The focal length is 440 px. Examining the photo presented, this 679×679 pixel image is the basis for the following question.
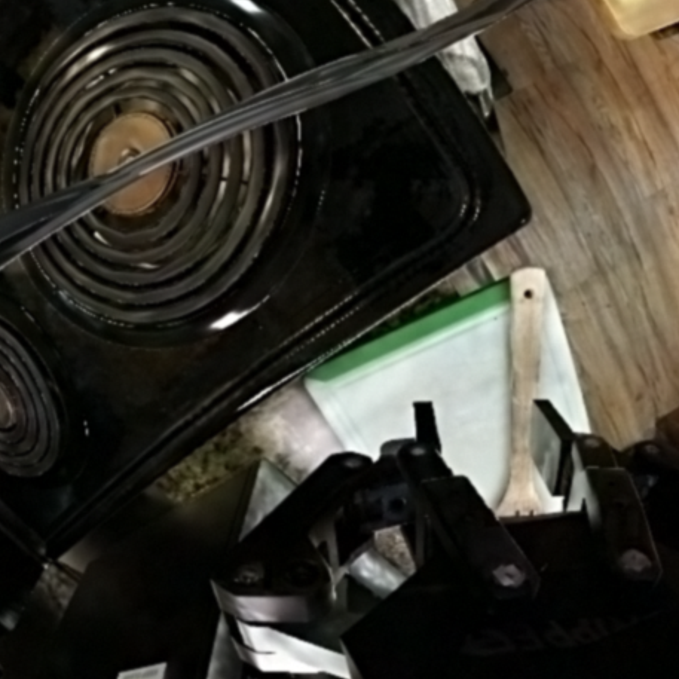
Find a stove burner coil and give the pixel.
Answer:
(159, 186)

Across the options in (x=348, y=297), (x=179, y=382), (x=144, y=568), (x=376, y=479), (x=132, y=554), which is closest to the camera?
(x=376, y=479)

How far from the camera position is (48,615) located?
0.412m

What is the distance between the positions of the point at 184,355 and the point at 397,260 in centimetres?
15.1

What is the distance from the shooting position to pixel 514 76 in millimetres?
954

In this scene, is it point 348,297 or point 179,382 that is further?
point 179,382

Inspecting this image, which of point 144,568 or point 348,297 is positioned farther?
point 144,568

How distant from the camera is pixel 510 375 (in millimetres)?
329

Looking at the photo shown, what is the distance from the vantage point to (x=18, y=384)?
0.288 meters

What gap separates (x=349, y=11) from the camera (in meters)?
0.200

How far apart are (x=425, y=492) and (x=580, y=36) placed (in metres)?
1.322

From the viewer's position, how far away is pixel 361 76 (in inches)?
3.62

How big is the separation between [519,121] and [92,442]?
1148 mm

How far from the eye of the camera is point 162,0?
19.8cm

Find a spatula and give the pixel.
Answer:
(522, 335)

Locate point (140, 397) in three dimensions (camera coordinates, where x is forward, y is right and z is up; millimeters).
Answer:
(300, -146, -39)

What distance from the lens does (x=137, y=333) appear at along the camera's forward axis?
0.908 feet

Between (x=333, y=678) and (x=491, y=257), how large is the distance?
1096mm

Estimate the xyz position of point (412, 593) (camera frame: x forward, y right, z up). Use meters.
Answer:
(0.072, 0.012, -0.047)
